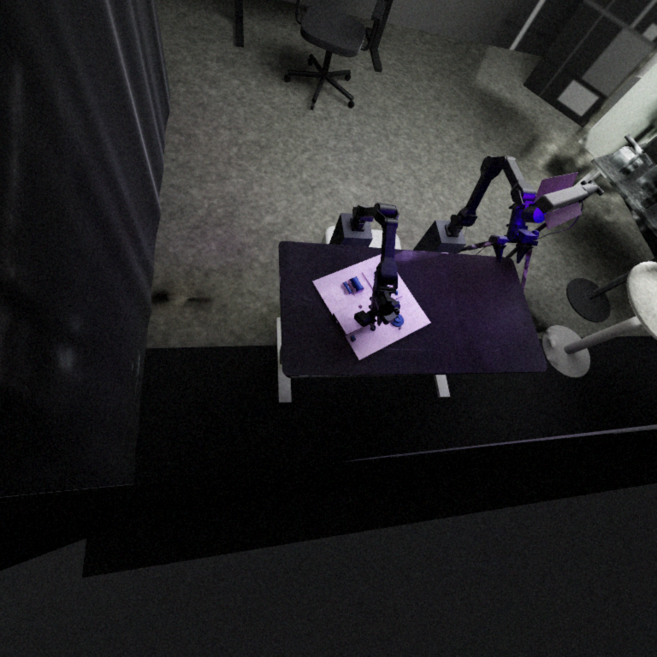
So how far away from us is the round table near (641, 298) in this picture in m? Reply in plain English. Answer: 1.94 meters.
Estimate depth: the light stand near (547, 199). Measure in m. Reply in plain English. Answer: Approximately 0.99 meters.
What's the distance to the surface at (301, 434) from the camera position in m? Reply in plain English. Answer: Maybe 1.97 meters.
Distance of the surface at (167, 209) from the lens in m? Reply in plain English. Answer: The camera is 2.34 meters from the surface at (167, 209).
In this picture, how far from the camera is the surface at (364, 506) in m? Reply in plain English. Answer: 1.90 meters from the camera.
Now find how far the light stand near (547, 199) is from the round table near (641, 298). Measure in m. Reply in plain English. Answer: The distance is about 1.45 meters.
